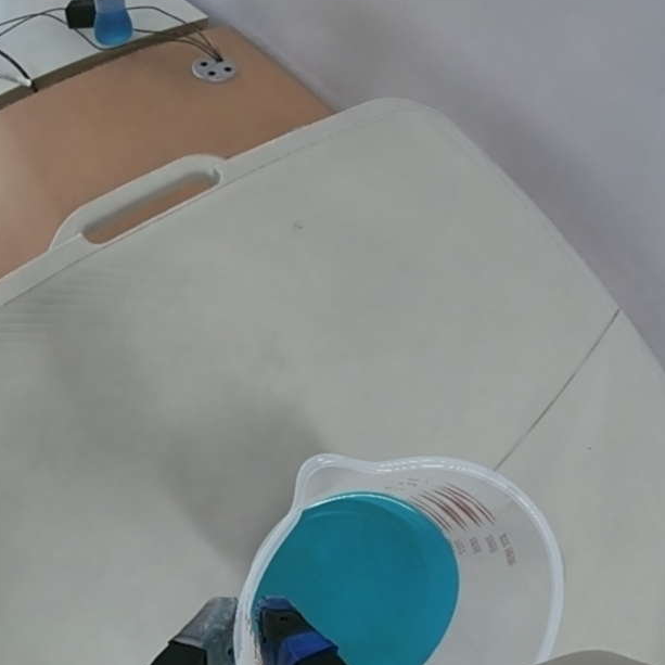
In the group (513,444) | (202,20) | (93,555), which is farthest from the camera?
(202,20)

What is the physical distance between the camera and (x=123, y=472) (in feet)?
0.71

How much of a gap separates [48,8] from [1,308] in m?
0.83

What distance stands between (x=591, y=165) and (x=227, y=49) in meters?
0.60

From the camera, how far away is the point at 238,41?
2.335 feet

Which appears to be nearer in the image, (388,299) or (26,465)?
(26,465)

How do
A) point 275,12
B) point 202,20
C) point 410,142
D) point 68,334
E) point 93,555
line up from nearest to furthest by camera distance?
1. point 93,555
2. point 68,334
3. point 410,142
4. point 275,12
5. point 202,20

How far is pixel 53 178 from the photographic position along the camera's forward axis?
516 millimetres

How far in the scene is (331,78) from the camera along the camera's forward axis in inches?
26.73

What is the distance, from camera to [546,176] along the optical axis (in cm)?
50.9

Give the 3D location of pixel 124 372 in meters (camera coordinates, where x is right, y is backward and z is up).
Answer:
(-0.112, -0.237, -0.022)

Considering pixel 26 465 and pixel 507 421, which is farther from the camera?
pixel 507 421

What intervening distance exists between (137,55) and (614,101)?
70.0 cm

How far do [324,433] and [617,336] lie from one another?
0.26m

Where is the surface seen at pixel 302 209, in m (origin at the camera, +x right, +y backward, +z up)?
(-0.019, -0.309, 0.082)

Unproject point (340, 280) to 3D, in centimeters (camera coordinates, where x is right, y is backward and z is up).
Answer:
(0.5, -29.4, 3.2)

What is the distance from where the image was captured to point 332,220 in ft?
1.02

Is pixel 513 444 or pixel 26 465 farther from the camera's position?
pixel 513 444

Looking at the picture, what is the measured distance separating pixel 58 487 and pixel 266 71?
707mm

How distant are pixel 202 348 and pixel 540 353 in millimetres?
228

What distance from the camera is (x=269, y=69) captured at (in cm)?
69.3

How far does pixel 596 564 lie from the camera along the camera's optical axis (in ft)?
0.86

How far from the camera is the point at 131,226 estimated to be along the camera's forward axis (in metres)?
0.52
